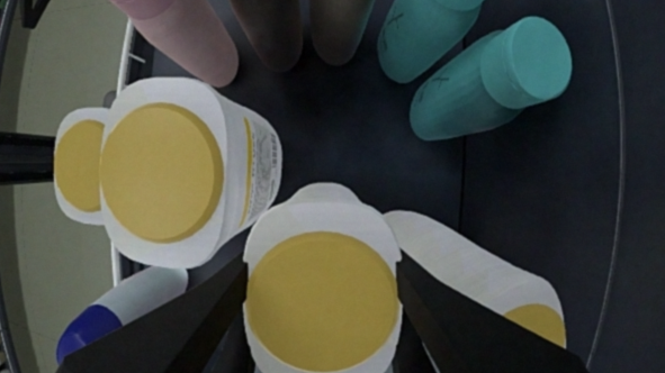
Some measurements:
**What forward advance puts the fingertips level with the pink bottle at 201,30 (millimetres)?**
120

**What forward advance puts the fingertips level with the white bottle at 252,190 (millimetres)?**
41

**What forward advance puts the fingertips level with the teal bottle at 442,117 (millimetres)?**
123

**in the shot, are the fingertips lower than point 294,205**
yes

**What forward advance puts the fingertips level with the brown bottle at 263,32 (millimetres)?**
124

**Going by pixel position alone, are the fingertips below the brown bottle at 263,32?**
yes

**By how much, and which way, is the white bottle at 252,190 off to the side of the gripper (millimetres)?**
left by 30

